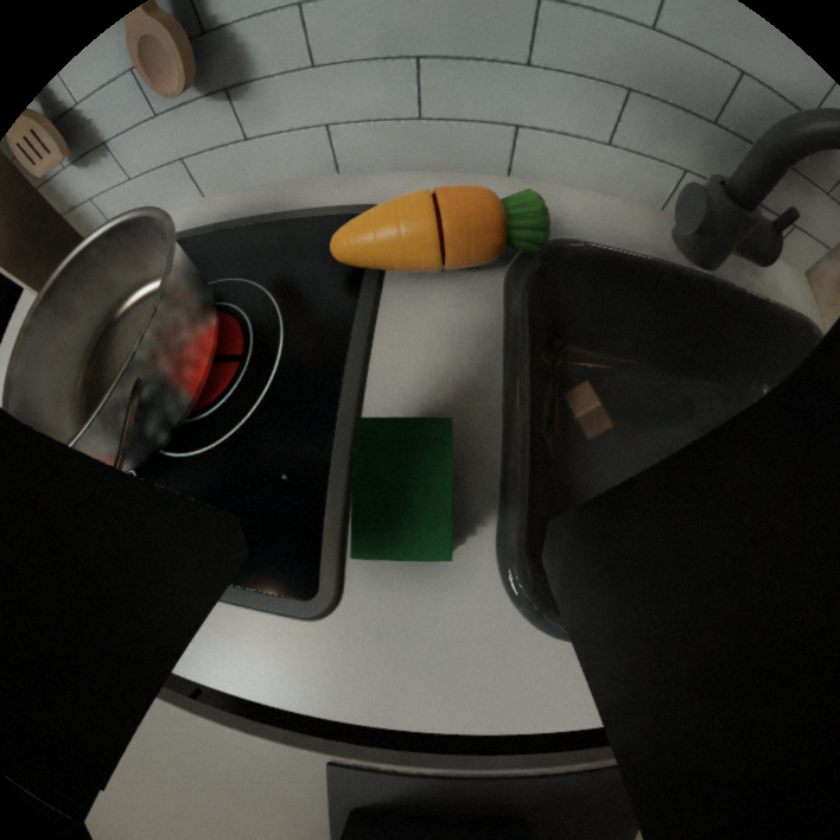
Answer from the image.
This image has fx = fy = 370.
The lateral correction needed for the silver metal pot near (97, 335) is to the left.
To be aimed dead at the tap lever, I should move in my camera view up.
For the fingers to line up with the tap lever, the hand should shift 197 millimetres right.
Measured from the fingertips in the gripper frame, the carrot near (364, 243) lies 17 millimetres left, 76 millimetres up and 80 millimetres forward.
